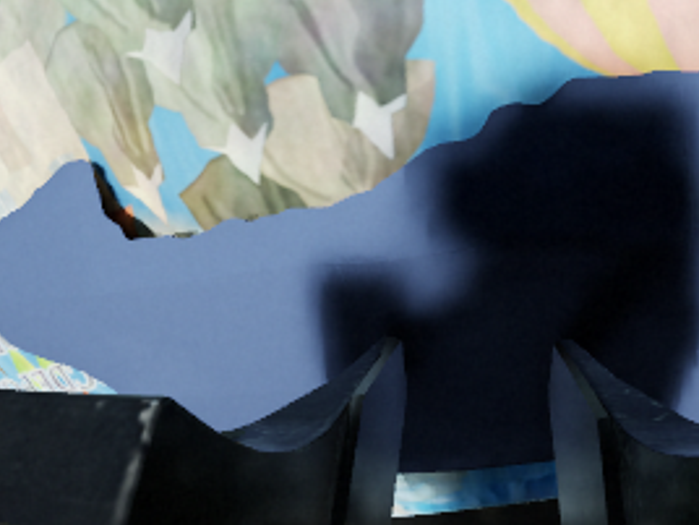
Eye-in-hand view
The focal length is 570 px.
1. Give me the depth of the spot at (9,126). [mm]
Somewhere near 160 mm.
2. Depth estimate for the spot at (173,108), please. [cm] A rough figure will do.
About 15 cm from the camera.
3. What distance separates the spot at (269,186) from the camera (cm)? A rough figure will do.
Roughly 15 cm.
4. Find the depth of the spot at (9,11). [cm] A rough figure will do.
The spot at (9,11) sits about 14 cm away.
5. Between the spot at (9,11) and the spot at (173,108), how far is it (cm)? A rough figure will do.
Looks like 6 cm.
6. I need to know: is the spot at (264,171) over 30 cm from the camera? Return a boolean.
False
